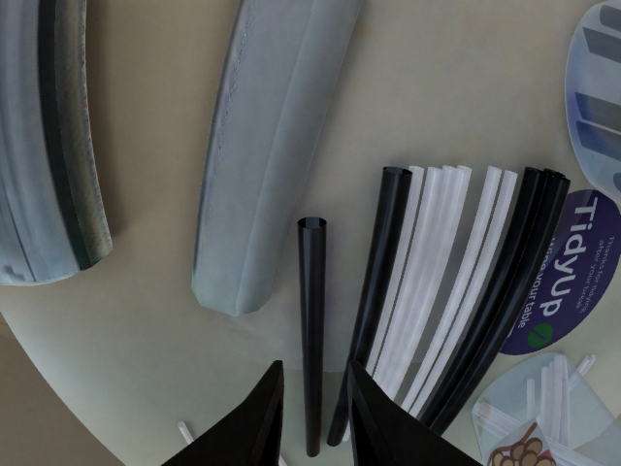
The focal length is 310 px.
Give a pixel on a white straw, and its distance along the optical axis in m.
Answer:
(408, 286), 0.133 m

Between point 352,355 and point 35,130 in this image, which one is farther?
point 352,355

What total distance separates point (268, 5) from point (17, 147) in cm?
10.3

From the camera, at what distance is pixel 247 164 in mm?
96

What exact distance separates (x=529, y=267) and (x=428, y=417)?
0.132 m

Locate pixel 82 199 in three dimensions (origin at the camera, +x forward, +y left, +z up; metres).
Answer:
(0.100, 0.090, 0.013)

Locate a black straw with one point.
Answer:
(310, 273)

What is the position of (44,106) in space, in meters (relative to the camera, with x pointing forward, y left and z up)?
(0.076, 0.096, 0.046)

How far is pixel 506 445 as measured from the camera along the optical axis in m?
0.135

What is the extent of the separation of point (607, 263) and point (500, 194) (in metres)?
0.120

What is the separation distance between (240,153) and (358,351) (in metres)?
0.108

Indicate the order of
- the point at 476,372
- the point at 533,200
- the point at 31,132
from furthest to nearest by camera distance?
the point at 476,372 > the point at 533,200 > the point at 31,132

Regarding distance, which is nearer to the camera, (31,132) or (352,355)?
(31,132)

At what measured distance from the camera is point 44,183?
0.087m

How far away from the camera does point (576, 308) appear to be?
0.499ft

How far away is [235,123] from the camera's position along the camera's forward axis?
0.090m

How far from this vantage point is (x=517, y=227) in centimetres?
11.7

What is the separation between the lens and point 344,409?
16.8cm

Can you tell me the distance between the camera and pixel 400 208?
0.364ft
